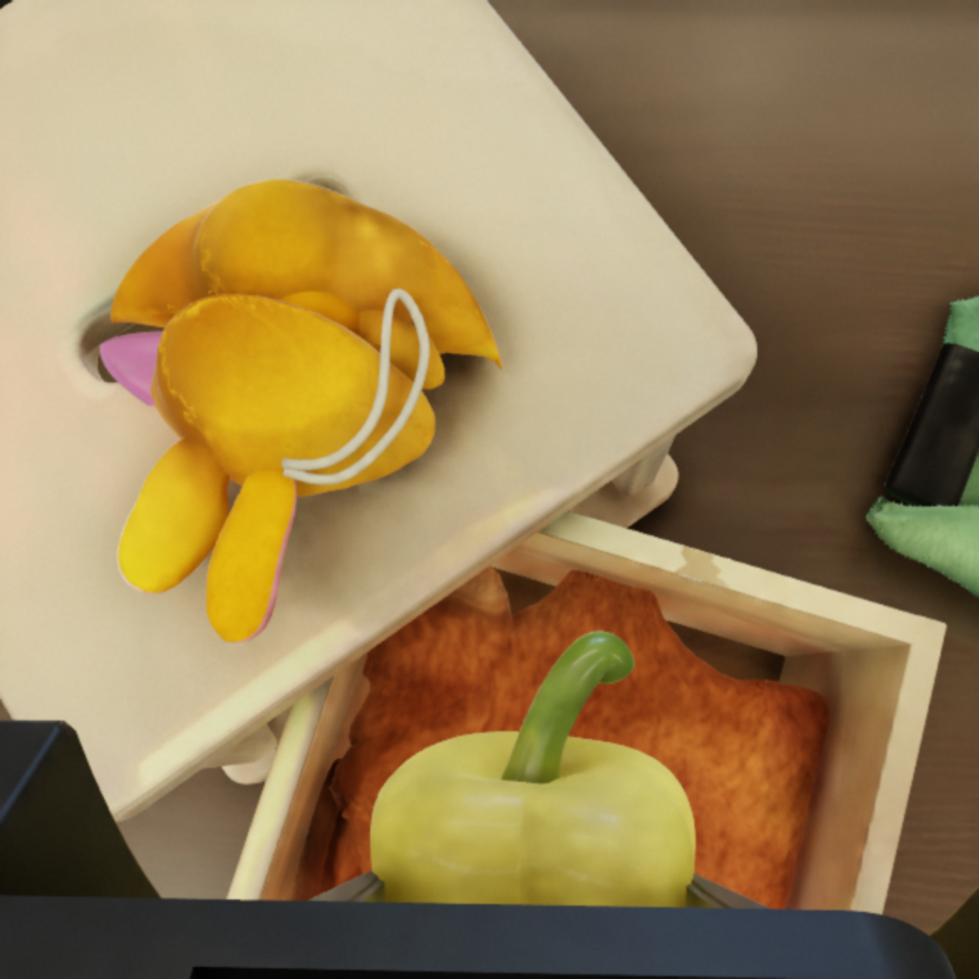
Forward distance along the gripper's axis, fingertips to the orange plush toy? Use millimeters. Digits only.
44

Figure out whether the orange plush toy lies left or right of the hand.
left

